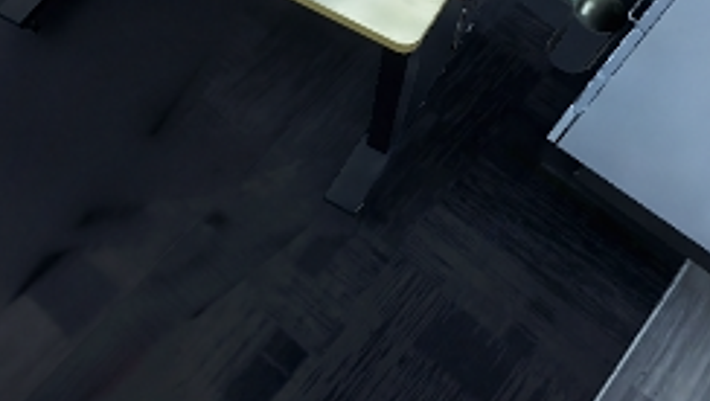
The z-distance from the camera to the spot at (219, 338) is 1.40 m.
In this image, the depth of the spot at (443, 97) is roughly 1.63 m.
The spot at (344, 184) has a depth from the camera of 1.44 m.
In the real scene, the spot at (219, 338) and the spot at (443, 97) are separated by 0.78 m, point to point.
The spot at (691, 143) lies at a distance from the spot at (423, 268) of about 0.59 m.
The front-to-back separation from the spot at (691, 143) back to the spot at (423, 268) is 0.29 m.
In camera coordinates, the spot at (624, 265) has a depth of 1.51 m.
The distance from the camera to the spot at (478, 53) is 1.67 m.
